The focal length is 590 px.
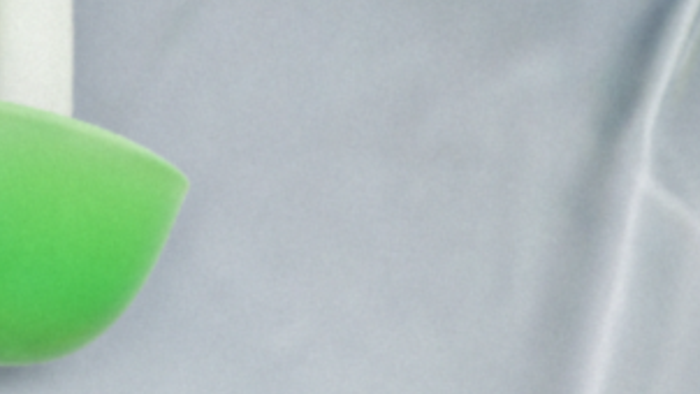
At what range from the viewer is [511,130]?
0.228 meters

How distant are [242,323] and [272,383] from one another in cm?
2.0

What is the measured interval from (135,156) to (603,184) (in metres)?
0.191

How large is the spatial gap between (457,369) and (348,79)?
0.101 meters

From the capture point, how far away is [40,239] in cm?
8.7

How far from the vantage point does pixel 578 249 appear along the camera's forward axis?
232mm

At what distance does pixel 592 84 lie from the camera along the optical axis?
0.820 ft

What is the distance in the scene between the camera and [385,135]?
20.4 cm

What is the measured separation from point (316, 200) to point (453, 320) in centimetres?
6.2

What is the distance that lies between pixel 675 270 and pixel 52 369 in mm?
228

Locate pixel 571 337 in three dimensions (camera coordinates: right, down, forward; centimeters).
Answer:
(7.4, 5.1, 22.3)

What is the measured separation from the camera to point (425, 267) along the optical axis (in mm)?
202

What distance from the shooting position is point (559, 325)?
223mm

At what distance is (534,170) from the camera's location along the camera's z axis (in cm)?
23.1

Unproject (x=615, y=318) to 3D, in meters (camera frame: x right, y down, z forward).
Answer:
(0.092, 0.046, 0.236)

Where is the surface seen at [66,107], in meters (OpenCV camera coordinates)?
(-0.061, -0.019, 0.120)

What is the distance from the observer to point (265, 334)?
0.172 m
